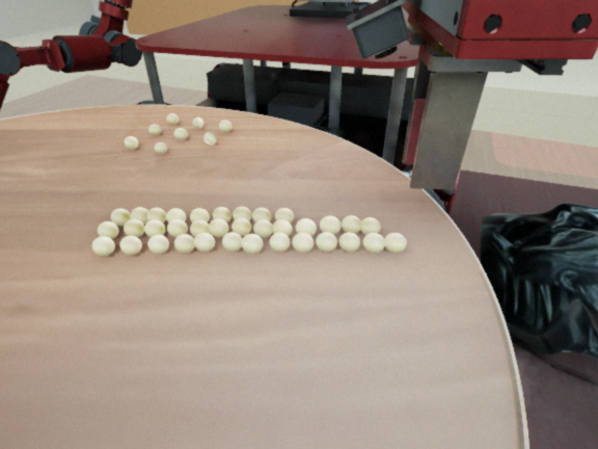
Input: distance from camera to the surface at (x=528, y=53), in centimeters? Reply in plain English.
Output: The estimated depth of the surface at (x=528, y=53) from the camera is 12.2 centimeters.
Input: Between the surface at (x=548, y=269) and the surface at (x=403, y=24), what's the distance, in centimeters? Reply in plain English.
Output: The surface at (x=548, y=269) and the surface at (x=403, y=24) sit about 46.5 centimeters from each other.
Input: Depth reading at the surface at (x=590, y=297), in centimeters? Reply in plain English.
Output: The surface at (x=590, y=297) lies at roughly 46.3 centimeters from the camera.
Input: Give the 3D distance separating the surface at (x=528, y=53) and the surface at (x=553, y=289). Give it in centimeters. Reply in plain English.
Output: A string stretched from the surface at (x=528, y=53) to the surface at (x=553, y=289) would measure 48.8 centimeters.
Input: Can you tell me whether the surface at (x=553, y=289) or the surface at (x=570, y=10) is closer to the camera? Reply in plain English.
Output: Of the surface at (x=553, y=289) and the surface at (x=570, y=10), the one in front from the camera's view is the surface at (x=570, y=10).
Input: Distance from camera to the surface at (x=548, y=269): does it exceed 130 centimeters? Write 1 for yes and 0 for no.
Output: 0
